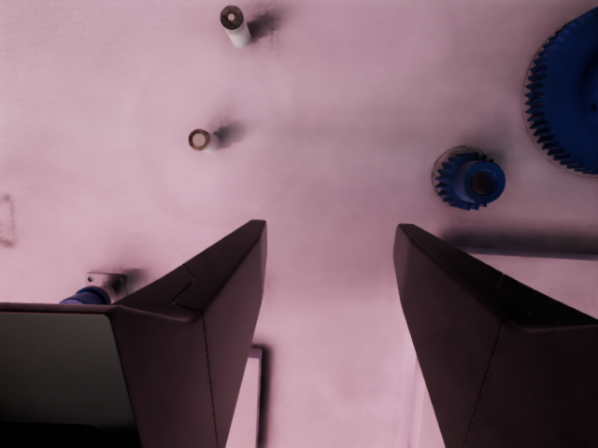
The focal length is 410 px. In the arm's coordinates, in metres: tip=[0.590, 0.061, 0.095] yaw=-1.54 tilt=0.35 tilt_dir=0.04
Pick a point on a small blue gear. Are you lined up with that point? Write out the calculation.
Small blue gear: at (455, 191)
Where the gripper would land: (322, 218)
Error right in the picture: about 0.048 m
Error up in the picture: about 0.013 m
Picture right, in the arm's axes = (cos(yaw), sin(yaw)) = (cos(-1.54), sin(-1.54)) = (0.031, -1.000)
Picture up, in the arm's axes = (-sin(yaw), cos(yaw)) = (1.000, 0.031)
Move = error right * picture right + error up * picture up = 0.048 * (0.031, -1.000) + 0.013 * (1.000, 0.031) = (0.014, -0.048) m
Goal = tip + move = (0.590, 0.061) + (0.014, -0.048) = (0.604, 0.013) m
Length of the move = sqrt(0.014^2 + (-0.048)^2) = 0.050 m
Lined up (within 0.02 m)? 0.050 >= 0.02, so no
